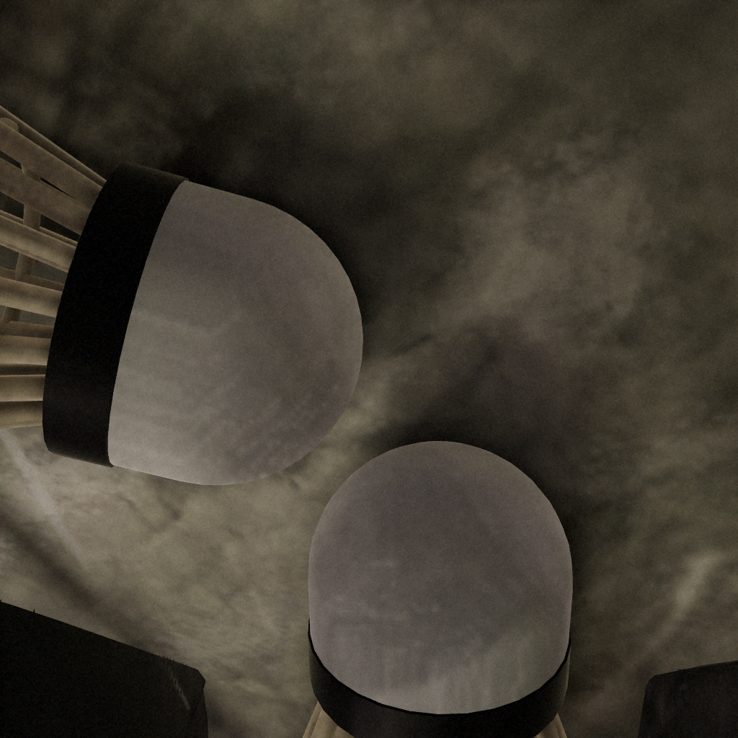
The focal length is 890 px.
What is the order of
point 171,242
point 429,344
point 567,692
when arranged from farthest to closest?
point 567,692, point 429,344, point 171,242

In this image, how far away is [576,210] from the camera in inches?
3.14

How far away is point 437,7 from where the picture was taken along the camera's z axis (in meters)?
0.074

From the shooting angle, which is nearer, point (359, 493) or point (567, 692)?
point (359, 493)

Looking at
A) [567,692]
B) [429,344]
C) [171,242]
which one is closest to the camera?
[171,242]

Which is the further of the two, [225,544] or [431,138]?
[225,544]

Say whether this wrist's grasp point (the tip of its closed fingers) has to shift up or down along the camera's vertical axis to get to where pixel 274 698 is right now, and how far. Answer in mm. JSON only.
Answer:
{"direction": "down", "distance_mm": 27}

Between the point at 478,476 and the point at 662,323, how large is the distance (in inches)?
0.89

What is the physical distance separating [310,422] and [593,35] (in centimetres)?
3.9

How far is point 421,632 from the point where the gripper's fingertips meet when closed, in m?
0.003

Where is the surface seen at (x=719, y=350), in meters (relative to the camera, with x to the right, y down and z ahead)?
(0.033, -0.002, 0.083)

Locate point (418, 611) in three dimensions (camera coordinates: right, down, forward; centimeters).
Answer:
(0.4, 2.1, 7.7)

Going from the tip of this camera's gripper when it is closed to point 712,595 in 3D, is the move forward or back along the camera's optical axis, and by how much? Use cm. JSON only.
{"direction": "forward", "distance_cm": 2.5}

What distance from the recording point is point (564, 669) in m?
0.086

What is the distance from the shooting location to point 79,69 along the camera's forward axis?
0.085 m

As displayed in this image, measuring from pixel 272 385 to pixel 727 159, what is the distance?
0.138 feet

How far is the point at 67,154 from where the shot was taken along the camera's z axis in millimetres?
79

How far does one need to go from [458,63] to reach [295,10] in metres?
0.015

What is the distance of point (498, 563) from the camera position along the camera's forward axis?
7.8 cm

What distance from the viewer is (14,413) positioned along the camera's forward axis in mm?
75

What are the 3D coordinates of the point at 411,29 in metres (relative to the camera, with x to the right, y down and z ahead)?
(0.004, -0.029, 0.075)

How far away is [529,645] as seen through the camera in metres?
0.080

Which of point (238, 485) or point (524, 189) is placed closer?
point (524, 189)

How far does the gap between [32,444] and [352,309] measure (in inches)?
2.31

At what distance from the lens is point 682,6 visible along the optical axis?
69 millimetres

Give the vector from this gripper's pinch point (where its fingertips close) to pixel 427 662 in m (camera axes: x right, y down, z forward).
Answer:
(0.000, 0.004, 0.003)
